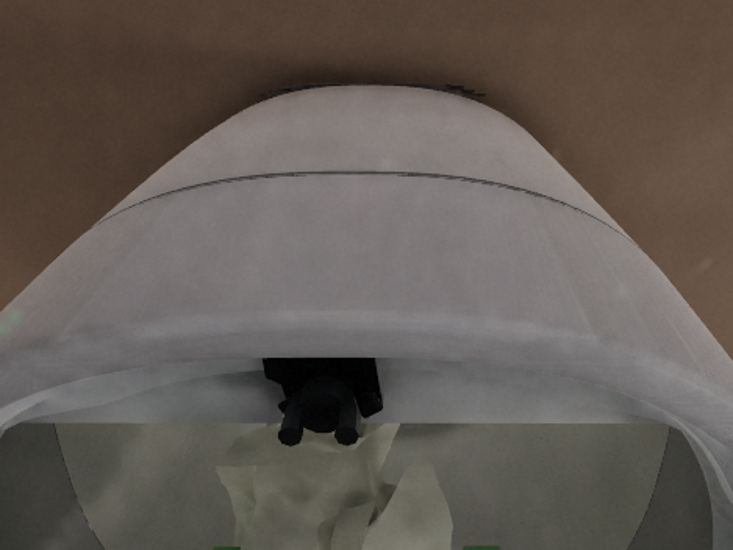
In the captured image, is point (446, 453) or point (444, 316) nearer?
point (444, 316)

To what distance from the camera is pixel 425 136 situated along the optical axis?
0.119 m

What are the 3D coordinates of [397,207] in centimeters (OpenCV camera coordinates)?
(0.4, -0.9, 8.5)

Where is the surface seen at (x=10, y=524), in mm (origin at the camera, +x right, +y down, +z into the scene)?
(-66, 47, 122)

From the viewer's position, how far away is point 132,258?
7.9 centimetres

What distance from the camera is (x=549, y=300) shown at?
2.62 inches

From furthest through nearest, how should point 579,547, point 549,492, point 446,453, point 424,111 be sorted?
point 446,453 → point 549,492 → point 579,547 → point 424,111

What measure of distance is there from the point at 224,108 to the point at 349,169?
0.342 ft

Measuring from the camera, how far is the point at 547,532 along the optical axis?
0.176 metres

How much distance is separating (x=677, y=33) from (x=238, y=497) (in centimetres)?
16.6

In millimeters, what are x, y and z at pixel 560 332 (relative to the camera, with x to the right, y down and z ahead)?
(19, 6, 62)

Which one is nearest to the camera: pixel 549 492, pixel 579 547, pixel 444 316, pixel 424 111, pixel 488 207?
pixel 444 316

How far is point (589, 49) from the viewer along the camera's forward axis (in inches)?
7.00

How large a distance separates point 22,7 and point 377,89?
10.2cm

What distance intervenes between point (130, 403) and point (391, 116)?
0.080 m

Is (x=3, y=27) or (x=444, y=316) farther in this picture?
(x=3, y=27)

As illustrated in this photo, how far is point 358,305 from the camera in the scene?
63mm

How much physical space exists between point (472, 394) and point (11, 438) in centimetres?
9.0

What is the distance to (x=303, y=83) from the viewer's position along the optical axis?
184mm

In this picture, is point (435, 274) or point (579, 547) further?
point (579, 547)

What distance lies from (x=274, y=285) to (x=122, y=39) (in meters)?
0.147

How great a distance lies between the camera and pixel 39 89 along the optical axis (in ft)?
0.623

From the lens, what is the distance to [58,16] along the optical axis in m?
0.181
